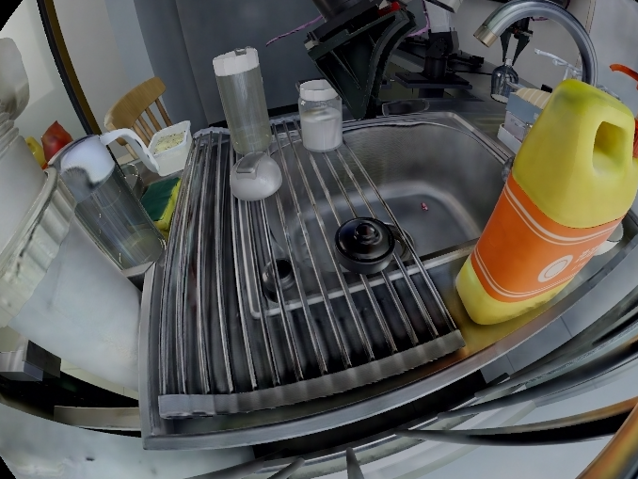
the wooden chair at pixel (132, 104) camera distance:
0.545 m
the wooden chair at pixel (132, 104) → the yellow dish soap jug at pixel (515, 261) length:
0.841 m
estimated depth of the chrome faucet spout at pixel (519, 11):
0.144 m
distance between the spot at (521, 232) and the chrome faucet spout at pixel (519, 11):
0.232 m
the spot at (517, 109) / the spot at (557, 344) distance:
0.583 m
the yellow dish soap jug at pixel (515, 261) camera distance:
0.153 m
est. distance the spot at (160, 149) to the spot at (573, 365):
0.992 m
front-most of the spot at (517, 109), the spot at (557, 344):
the spot at (517, 109)
